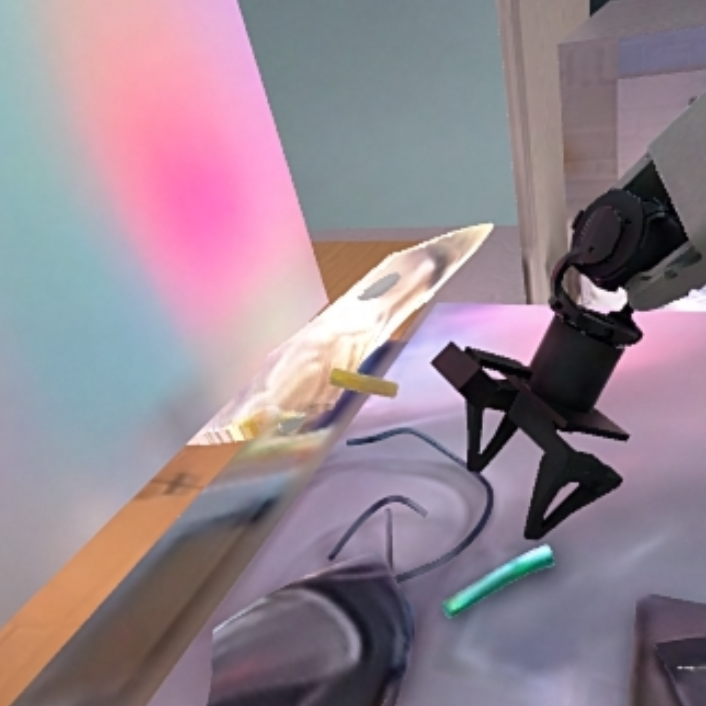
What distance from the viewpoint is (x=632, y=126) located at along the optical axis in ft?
3.978

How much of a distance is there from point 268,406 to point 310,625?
1.114 ft

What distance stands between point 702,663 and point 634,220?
1.027 ft

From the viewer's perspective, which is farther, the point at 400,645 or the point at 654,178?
the point at 400,645

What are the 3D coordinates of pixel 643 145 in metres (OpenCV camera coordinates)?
(0.647, -0.455, 1.223)

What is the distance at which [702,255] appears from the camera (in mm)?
331

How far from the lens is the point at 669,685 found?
0.363 meters

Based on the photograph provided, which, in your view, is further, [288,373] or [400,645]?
[288,373]

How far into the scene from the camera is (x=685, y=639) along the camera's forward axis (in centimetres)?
38.4

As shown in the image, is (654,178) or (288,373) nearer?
(654,178)

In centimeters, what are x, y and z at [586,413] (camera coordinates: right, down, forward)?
(17.3, 4.4, 40.9)

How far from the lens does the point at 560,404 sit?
0.403 m

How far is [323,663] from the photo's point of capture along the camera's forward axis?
43.7cm

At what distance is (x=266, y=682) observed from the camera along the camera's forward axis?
0.429 m

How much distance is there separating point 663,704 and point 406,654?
7.29 inches

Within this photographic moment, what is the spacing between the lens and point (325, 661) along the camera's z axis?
0.438 m

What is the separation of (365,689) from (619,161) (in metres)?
1.233

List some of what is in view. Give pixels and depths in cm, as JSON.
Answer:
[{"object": "green rod", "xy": [476, 590], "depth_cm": 48.1}, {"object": "large grey box", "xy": [599, 139], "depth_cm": 126.7}]
